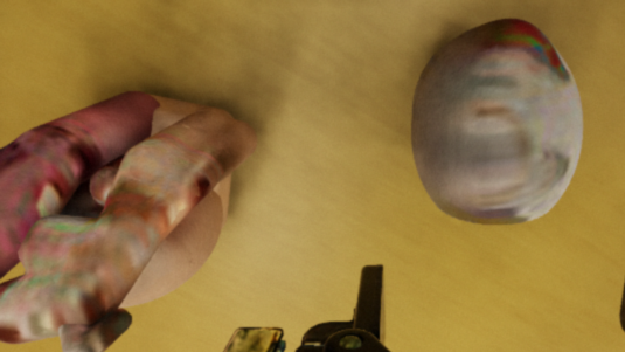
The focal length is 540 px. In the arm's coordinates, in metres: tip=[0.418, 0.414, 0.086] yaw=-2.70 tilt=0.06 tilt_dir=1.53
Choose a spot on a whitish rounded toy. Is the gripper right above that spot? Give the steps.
Whitish rounded toy: pixel (527, 115)
Spot straight below the gripper: (459, 163)
Offset right in the picture ≈ 0.010 m
Offset up in the picture ≈ 0.045 m
Picture right, in the arm's axes = (cos(yaw), sin(yaw)) = (cos(-2.70), sin(-2.70)) = (-0.904, -0.427)
Picture up, in the arm's axes = (-sin(yaw), cos(yaw)) = (0.427, -0.904)
Move = offset right * picture right + offset up * picture up = 0.010 * (-0.904, -0.427) + 0.045 * (0.427, -0.904) = (0.010, -0.045) m
Target = tip + move = (0.418, 0.414) + (0.010, -0.045) = (0.428, 0.369) m
Distance to move = sqrt(0.010^2 + (-0.045)^2) = 0.046 m
Lined up (within 0.02 m)? 0.046 >= 0.02, so no
